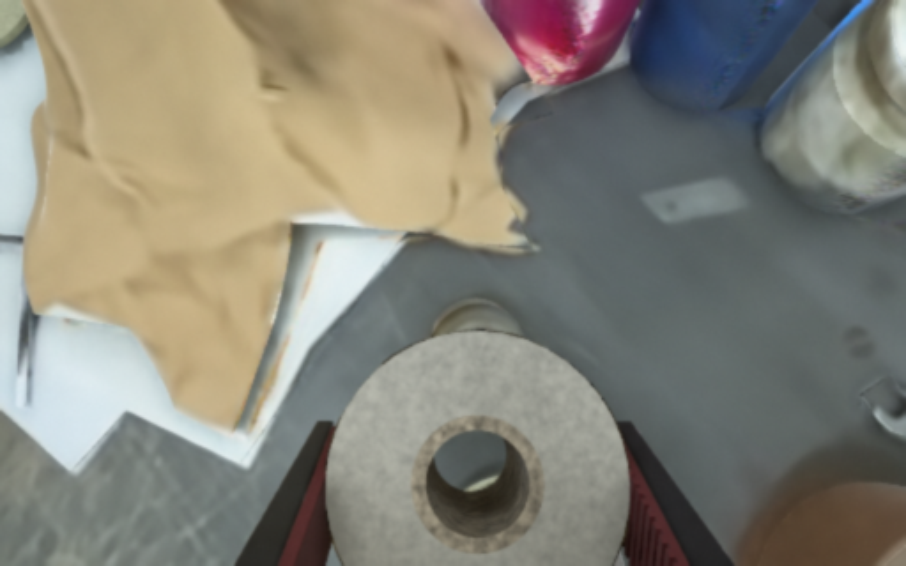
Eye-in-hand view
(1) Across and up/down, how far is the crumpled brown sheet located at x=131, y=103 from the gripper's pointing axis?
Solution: 160 mm to the left; 100 mm up
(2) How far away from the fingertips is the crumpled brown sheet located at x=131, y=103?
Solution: approx. 236 mm
